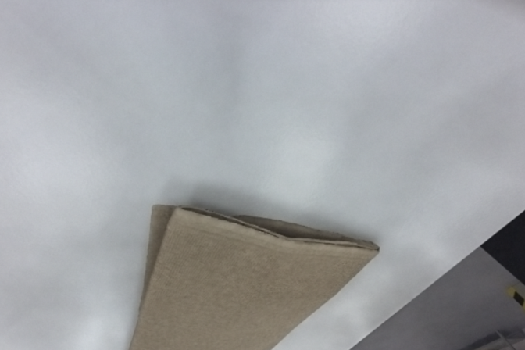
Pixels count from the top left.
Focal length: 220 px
The sideways correction needed to align the end effector with point column 52, row 144 is 12 centimetres left.
Between point column 76, row 112 and the brown towel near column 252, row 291, the closer to the fingers is the brown towel.
To bring the tool in line with point column 423, row 107, nudge it right.
Projected onto the approach axis, the distance from the fingertips to point column 423, row 107 comes to 6 centimetres.
